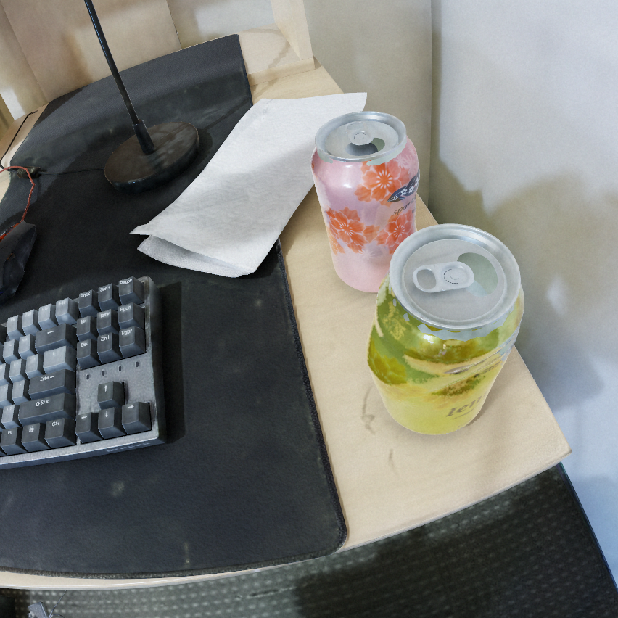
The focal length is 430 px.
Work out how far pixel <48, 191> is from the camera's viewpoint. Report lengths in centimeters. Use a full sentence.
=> Pixel <48, 191> sits 48.8 cm from the camera.
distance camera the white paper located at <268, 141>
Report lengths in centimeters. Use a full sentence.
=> The camera's distance to the white paper located at <268, 141> comes out to 44.7 cm.
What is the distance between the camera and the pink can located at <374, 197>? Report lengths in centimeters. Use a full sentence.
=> In this image, the depth of the pink can located at <374, 197> is roughly 23.0 cm.
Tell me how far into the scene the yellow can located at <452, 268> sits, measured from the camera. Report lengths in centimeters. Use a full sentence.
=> The z-distance from the camera to the yellow can located at <452, 268> is 16.8 cm.
